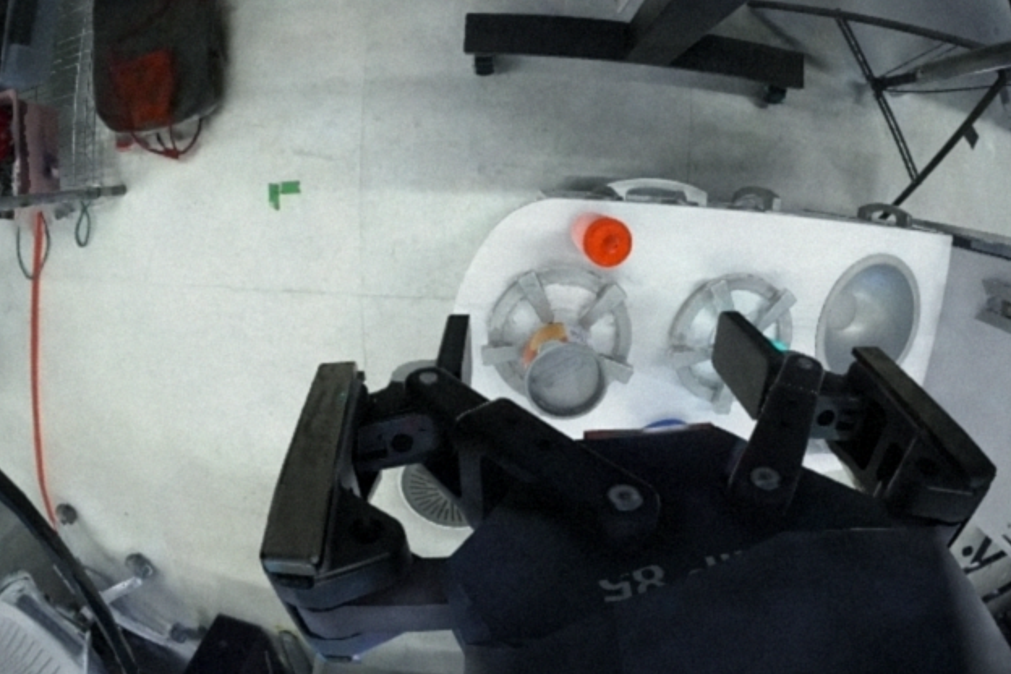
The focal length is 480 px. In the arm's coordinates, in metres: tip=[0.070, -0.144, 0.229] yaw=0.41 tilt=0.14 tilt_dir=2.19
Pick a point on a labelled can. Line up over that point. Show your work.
Labelled can: at (563, 332)
Going straight down, the gripper lands at: (550, 235)
Error right in the picture ≈ 0.008 m
Error up in the picture ≈ -0.071 m
Picture right, in the arm's axes = (cos(yaw), sin(yaw)) = (cos(0.41), sin(0.41)) = (0.917, 0.399)
Picture up, in the arm's axes = (-sin(yaw), cos(yaw)) = (-0.399, 0.917)
Move = error right × picture right + error up × picture up = 0.008 × (0.917, 0.399) + (-0.071) × (-0.399, 0.917) = (0.036, -0.062) m
Target = tip + move = (0.070, -0.144) + (0.036, -0.062) = (0.106, -0.206) m
Distance to move = √(0.036² + (-0.062)²) = 0.072 m
Lined up to begin with (within 0.02 m)? 0.072 ≥ 0.02, so no
